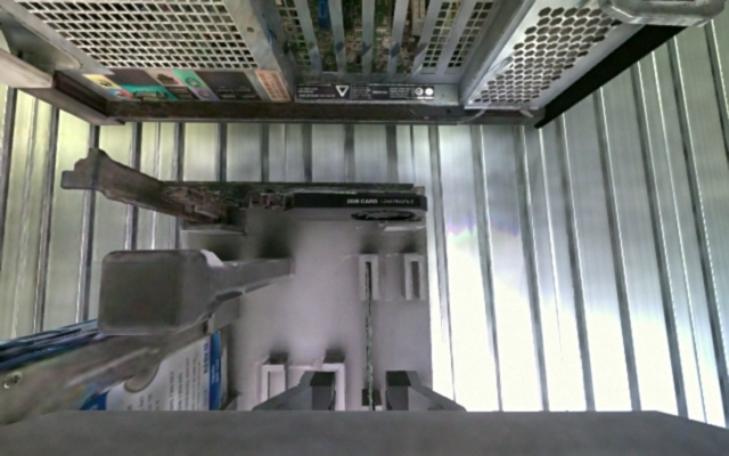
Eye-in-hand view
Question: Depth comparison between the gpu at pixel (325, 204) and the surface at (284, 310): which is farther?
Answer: I think the surface at (284, 310).

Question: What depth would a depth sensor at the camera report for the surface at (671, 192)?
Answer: Estimated at 246mm.

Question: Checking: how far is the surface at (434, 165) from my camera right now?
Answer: 259mm, roughly.

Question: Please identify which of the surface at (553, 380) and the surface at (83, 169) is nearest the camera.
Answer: The surface at (83, 169).

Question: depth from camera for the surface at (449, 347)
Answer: Approximately 243mm.

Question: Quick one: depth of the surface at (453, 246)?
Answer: 240mm.

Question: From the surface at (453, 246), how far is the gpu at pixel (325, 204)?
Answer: Somewhere around 138mm.

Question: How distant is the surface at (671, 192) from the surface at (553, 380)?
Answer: Around 207mm, point to point.

